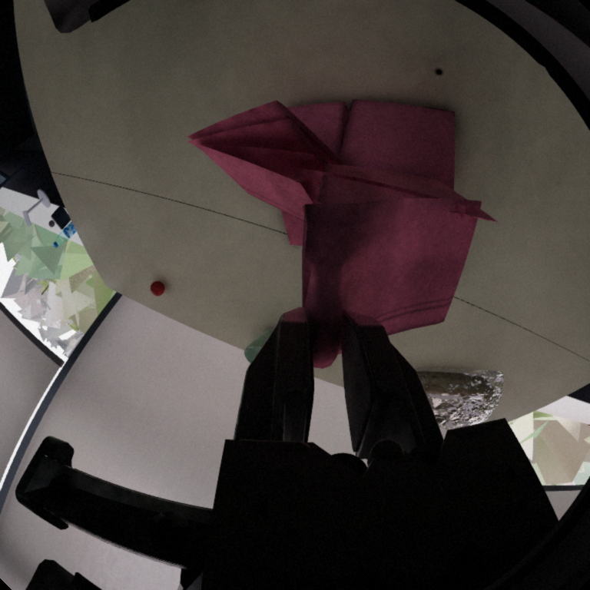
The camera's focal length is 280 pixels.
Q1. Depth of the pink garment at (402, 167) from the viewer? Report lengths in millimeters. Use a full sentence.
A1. The camera depth at the pink garment at (402, 167) is 172 millimetres.

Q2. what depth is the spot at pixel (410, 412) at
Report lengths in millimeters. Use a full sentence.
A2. Judging by eye, the spot at pixel (410, 412) is 49 millimetres from the camera.

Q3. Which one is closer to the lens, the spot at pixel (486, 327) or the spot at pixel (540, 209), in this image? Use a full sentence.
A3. Between the spot at pixel (540, 209) and the spot at pixel (486, 327), the nearer to the camera turns out to be the spot at pixel (540, 209).

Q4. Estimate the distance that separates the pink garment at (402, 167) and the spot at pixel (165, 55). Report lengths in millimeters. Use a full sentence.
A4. Going straight from the pink garment at (402, 167) to the spot at pixel (165, 55) covers 265 millimetres.

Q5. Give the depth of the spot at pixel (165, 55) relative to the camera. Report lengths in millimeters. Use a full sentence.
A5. Relative to the camera, the spot at pixel (165, 55) sits at a depth of 197 millimetres.

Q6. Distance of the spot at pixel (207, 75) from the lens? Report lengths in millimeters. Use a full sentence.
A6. Looking through the camera, the spot at pixel (207, 75) is about 211 millimetres away.

